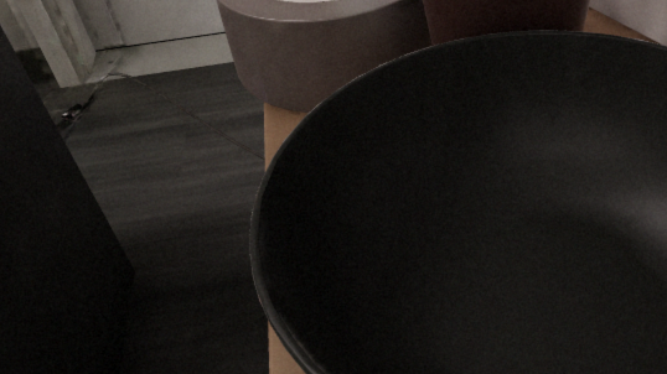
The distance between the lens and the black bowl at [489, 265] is 24 centimetres.
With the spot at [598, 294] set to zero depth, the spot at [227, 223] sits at 114 centimetres.
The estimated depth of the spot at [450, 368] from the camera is 22 centimetres.
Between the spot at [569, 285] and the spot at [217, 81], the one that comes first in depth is the spot at [569, 285].
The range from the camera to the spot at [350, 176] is 25 centimetres.
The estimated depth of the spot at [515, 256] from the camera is 24 centimetres.
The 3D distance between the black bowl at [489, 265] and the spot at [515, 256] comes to 1 centimetre.
